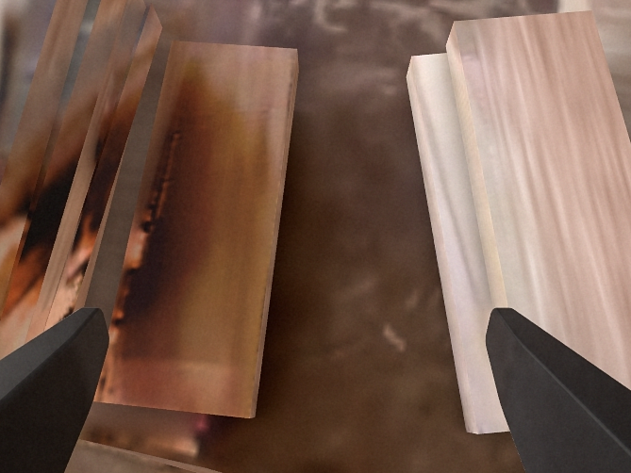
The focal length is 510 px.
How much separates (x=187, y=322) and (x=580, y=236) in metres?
0.18

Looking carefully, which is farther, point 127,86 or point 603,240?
point 127,86

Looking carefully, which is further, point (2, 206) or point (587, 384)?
point (2, 206)

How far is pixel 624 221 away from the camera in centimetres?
23.3

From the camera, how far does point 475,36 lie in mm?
266

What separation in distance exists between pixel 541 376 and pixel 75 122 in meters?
0.21

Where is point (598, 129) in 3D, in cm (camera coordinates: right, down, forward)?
(13.6, -5.1, 24.8)

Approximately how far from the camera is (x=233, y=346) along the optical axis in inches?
9.37

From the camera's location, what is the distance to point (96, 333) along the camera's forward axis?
0.11 metres

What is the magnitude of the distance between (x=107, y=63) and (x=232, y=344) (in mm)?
145

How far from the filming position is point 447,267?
0.25 metres

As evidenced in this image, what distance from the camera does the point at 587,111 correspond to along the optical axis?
0.824ft

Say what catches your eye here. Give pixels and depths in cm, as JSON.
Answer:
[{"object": "orange-brown plank", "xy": [230, 109], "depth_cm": 27.8}]

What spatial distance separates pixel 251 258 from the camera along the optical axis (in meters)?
0.25

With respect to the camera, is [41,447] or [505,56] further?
[505,56]

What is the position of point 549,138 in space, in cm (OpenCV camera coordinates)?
(11.2, -4.7, 24.7)

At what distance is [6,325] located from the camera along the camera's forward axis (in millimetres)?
188

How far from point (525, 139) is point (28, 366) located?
22.9cm
